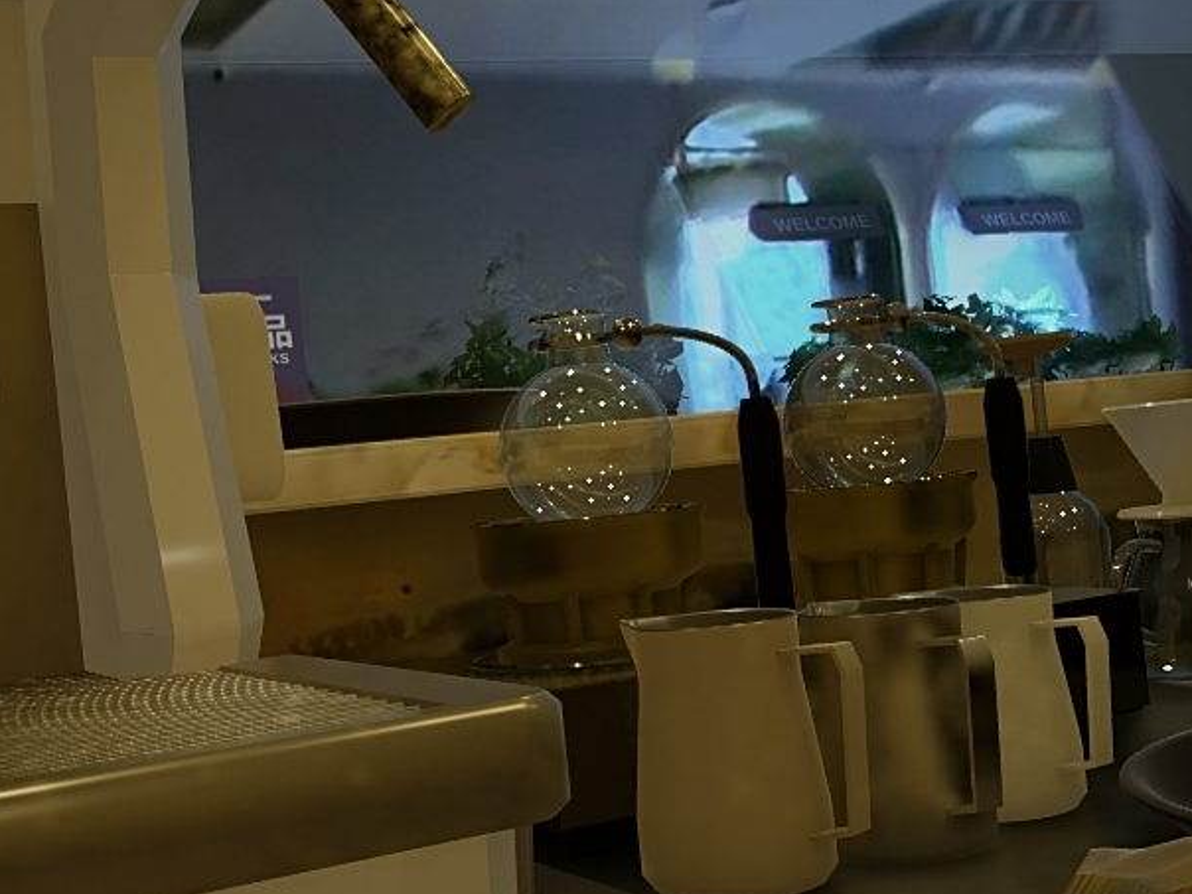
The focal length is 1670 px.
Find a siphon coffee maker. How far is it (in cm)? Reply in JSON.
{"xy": [616, 447], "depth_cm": 86.7}
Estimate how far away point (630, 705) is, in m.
0.803
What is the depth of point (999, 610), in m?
0.788
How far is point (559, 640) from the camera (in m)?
0.875
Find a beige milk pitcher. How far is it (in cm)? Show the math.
Position in the image: (758, 792)
Endpoints: (637, 764), (866, 743)
Span in pixels = sqrt((866 - 637)^2 + (764 - 743)^2) = 230 px
Physical span: about 9.8 cm
Depth = focal length * physical span / span in pixels = 1670 * 9.8 / 230 = 71.2 cm
